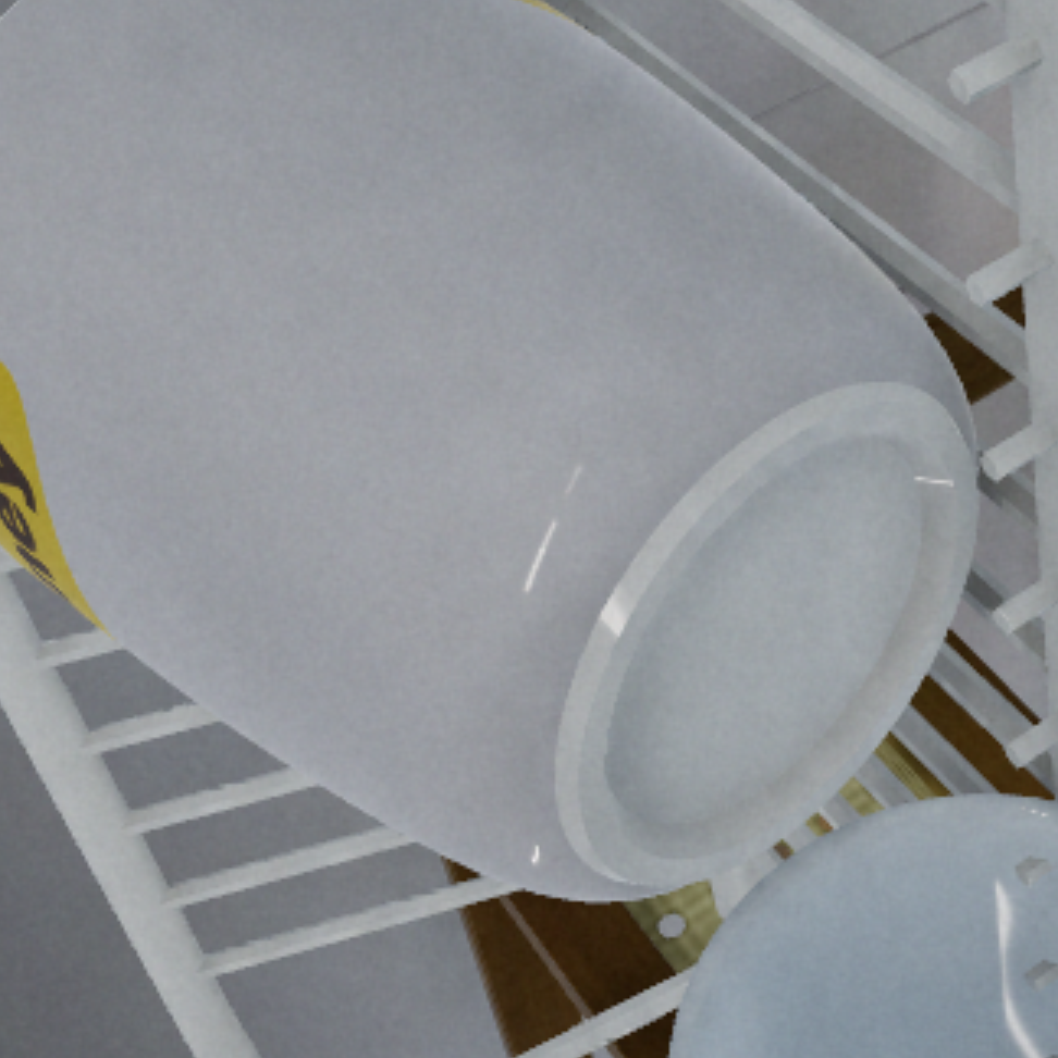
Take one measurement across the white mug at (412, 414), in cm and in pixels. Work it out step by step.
Physical size ~ 7.5 cm
Endpoints: (197, 701), (662, 81)
Size in pixels = sqrt((662 - 197)**2 + (701 - 81)**2) = 775 px
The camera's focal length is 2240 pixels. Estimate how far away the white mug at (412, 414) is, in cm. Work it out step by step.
Distance = focal length * physical size / size in pixels = 2240 * 7.5 / 775 = 21.7 cm
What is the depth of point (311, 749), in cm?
20.7
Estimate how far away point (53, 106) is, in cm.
21.8
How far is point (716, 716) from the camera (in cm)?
21.1
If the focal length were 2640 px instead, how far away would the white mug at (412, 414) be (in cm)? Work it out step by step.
Distance = focal length * physical size / size in pixels = 2640 * 7.5 / 775 = 25.5 cm
